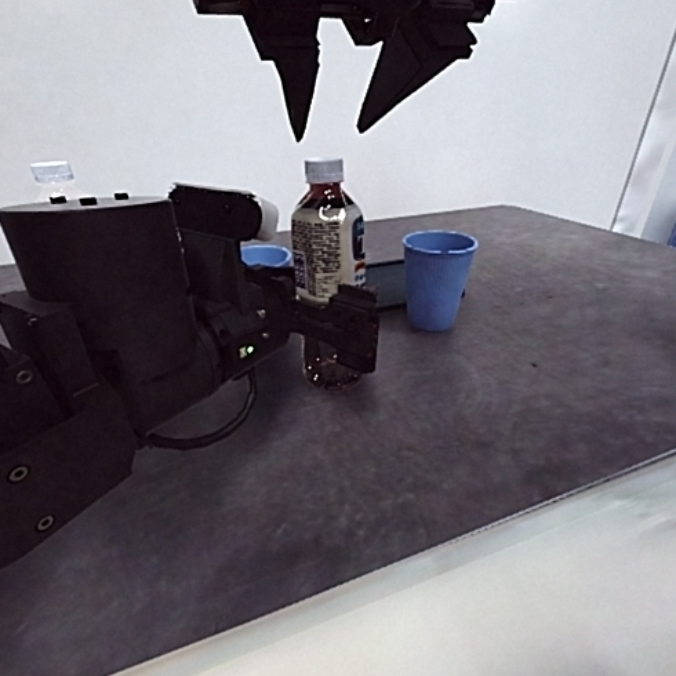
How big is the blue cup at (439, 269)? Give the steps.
True size ≈ 12.7 cm
Edges: (439, 230), (439, 332)
Size in the image = 332 - 230 = 102 px
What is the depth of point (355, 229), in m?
0.274
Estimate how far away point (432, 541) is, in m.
0.218
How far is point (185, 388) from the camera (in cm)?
17.2
